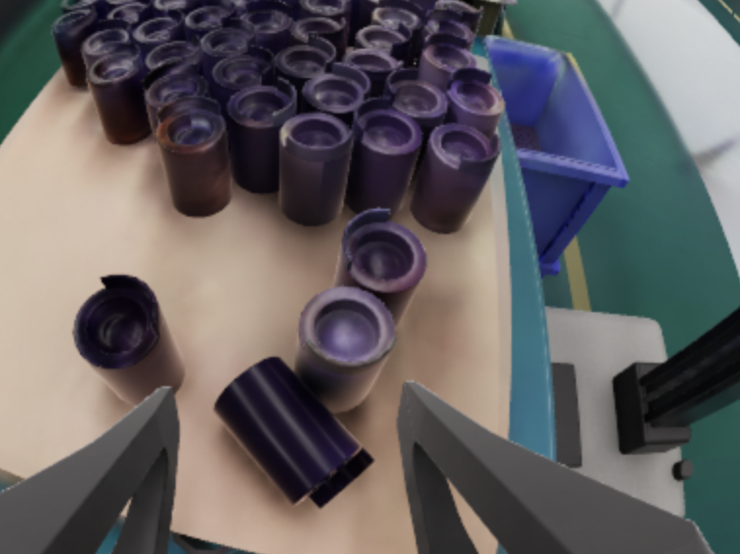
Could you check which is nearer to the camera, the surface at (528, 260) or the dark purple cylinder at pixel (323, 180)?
dark purple cylinder at pixel (323, 180)

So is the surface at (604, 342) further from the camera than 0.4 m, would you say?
Yes

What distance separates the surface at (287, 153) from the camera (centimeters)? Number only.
18.7

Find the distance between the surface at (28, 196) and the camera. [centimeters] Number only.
20.6

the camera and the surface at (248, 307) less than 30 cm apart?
Yes

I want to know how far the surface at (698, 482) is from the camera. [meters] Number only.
1.003

